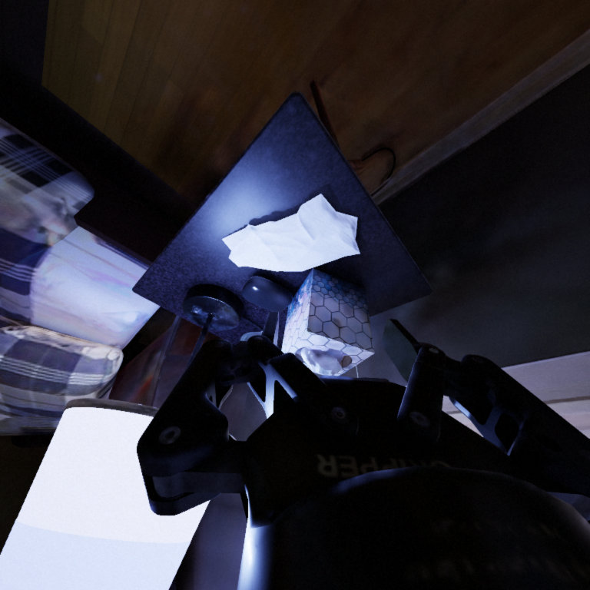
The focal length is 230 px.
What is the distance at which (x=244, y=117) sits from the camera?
2.558 feet

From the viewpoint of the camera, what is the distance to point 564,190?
0.439m

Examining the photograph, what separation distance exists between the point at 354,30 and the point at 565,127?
0.570 metres

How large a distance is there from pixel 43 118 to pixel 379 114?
1212 mm

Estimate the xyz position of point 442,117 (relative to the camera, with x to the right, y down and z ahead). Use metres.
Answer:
(0.475, -0.571, 0.733)

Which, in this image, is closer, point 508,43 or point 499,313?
point 499,313

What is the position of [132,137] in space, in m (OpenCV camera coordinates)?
(-0.616, -0.595, 0.860)

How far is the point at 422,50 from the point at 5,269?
1.177 m

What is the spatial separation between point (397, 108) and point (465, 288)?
2.084 ft

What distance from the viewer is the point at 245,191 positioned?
0.299 metres

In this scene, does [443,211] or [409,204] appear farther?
[409,204]

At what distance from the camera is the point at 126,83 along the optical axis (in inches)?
29.21

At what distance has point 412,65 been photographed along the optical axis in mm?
653

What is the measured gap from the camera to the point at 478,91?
68.0 centimetres

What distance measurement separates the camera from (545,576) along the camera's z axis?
1.06 inches

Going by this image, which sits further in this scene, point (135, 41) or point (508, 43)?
point (135, 41)

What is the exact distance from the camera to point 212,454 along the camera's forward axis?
0.219 feet
